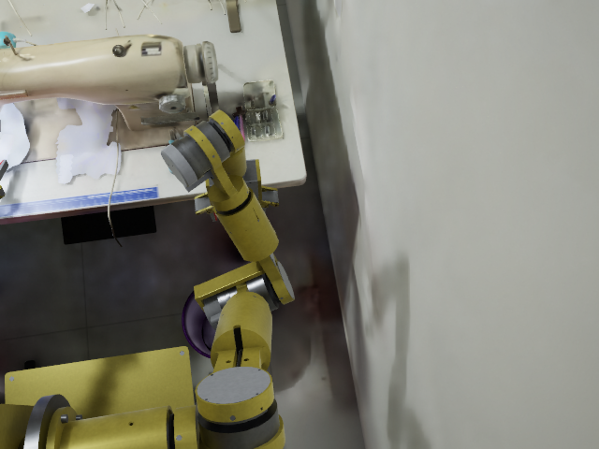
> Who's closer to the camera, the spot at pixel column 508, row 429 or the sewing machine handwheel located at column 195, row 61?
spot at pixel column 508, row 429
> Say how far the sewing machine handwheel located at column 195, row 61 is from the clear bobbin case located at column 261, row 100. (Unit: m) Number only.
0.24
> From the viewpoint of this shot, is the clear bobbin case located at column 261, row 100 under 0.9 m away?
no
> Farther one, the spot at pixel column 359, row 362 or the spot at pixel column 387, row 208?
spot at pixel column 359, row 362
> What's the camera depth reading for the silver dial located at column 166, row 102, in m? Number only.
1.26
